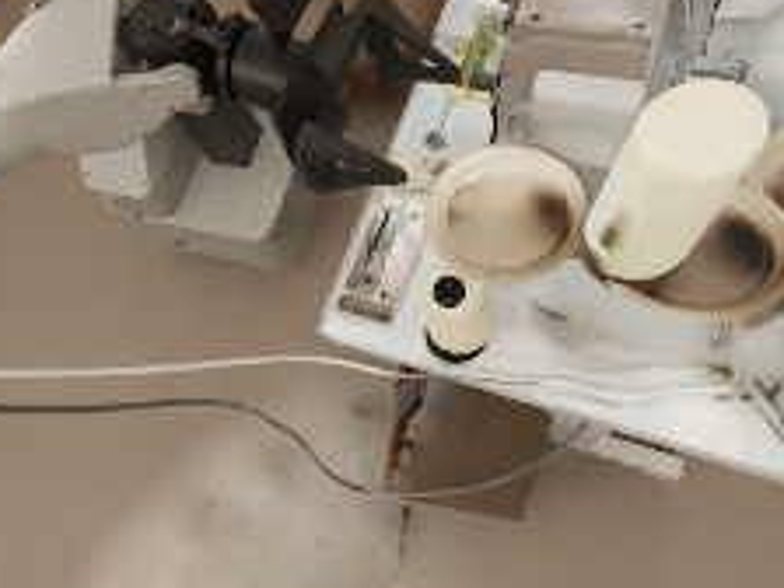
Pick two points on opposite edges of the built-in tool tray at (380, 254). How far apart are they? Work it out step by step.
Actual span ≈ 9.0 cm
Endpoints: (350, 244), (416, 268)
Apparent span = sqrt((416 - 350)^2 + (268 - 244)^2) = 70 px
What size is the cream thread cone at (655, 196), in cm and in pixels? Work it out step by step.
Actual span ≈ 15.2 cm
Endpoints: (598, 279), (734, 84)
Apparent span = sqrt((734 - 598)^2 + (279 - 84)^2) = 238 px
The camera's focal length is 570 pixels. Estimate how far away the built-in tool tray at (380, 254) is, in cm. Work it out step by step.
Depth = focal length * actual span / apparent span = 570 * 9.0 / 70 = 73.3 cm
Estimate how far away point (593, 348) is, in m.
0.612
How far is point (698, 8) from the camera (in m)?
0.692
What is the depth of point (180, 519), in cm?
147.7
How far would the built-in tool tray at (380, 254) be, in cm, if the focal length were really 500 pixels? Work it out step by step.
Depth = focal length * actual span / apparent span = 500 * 9.0 / 70 = 64.3 cm
